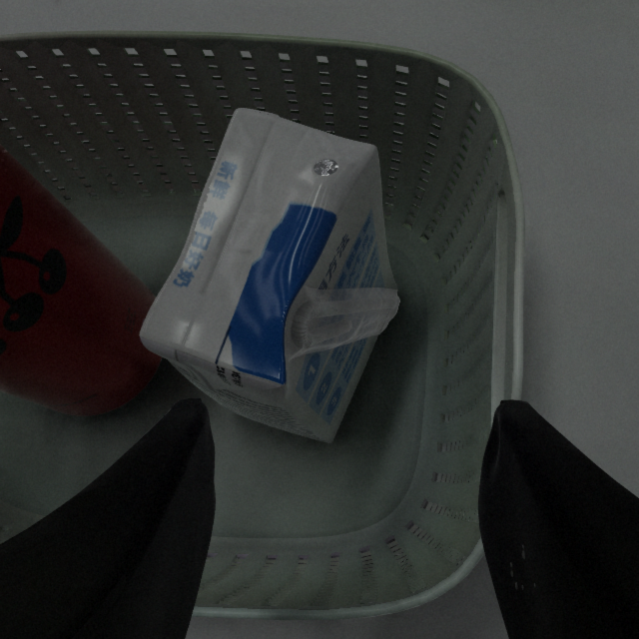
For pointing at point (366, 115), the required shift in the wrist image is up.
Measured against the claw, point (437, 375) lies right.
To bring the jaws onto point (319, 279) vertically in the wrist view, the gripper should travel 0.4 centimeters up.
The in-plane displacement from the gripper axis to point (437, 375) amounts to 3.2 centimeters right and 5.7 centimeters down.
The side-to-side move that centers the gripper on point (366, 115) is 0.6 centimeters right.
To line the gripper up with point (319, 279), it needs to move 0.7 centimeters left.
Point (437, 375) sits 26.2 centimeters from the camera.
